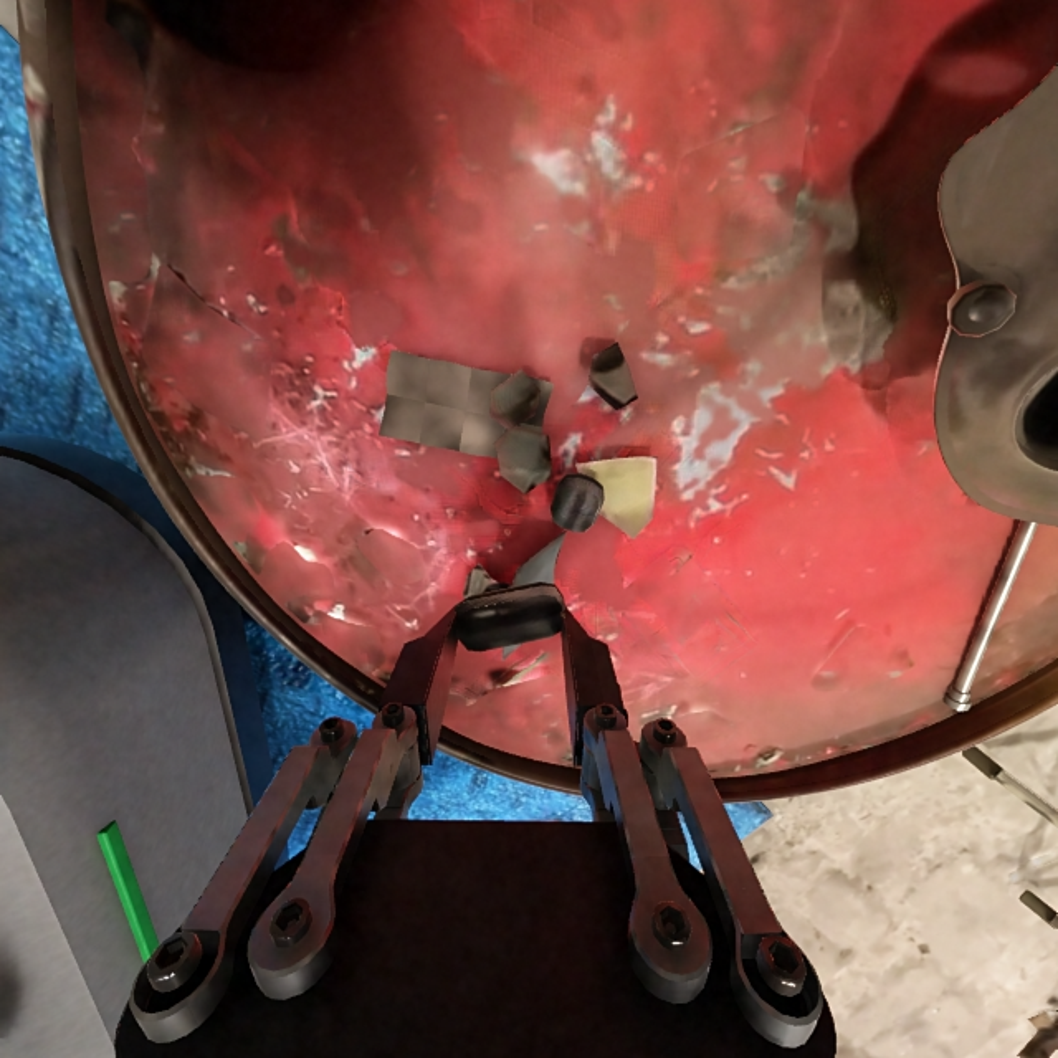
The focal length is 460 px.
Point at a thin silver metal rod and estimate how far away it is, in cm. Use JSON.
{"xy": [956, 701], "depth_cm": 26.0}
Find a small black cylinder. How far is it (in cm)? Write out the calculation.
Pixel: (506, 615)
Endpoints: (456, 627), (565, 605)
Apparent size = sqrt((565 - 456)^2 + (627 - 605)^2) = 111 px
Physical size ≈ 3.9 cm
Depth = focal length * physical size / apparent size = 460 * 3.9 / 111 = 16.2 cm
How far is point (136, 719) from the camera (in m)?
0.293
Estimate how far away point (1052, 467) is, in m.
0.137
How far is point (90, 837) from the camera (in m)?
0.264
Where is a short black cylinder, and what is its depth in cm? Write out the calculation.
Pixel: (576, 500)
Endpoints: (568, 530), (586, 474)
Apparent size = sqrt((586 - 568)^2 + (530 - 474)^2) = 59 px
Physical size ≈ 2.6 cm
Depth = focal length * physical size / apparent size = 460 * 2.6 / 59 = 20.3 cm
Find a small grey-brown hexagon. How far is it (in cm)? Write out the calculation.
Pixel: (508, 404)
Endpoints: (491, 418), (536, 385)
Apparent size = sqrt((536 - 491)^2 + (418 - 385)^2) = 56 px
Physical size ≈ 2.2 cm
Depth = focal length * physical size / apparent size = 460 * 2.2 / 56 = 18.1 cm
